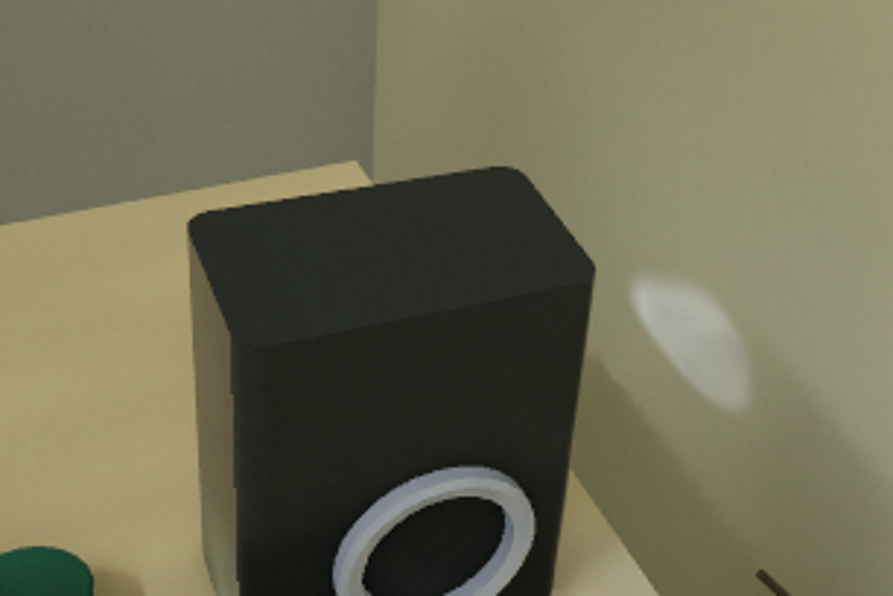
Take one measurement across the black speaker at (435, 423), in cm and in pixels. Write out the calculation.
Actual size ≈ 17.2 cm
Edge pixels: (198, 435), (577, 416)
Apparent size = √((577 − 198)² + (435 − 416)²) = 379 px
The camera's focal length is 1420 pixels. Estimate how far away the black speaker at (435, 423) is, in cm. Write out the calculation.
Distance = focal length × actual size / apparent size = 1420 × 17.2 / 379 = 64.4 cm
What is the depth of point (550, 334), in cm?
62.5
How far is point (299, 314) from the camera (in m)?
0.575
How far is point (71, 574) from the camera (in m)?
0.657
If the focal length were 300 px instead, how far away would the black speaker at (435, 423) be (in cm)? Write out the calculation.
Distance = focal length × actual size / apparent size = 300 × 17.2 / 379 = 13.6 cm
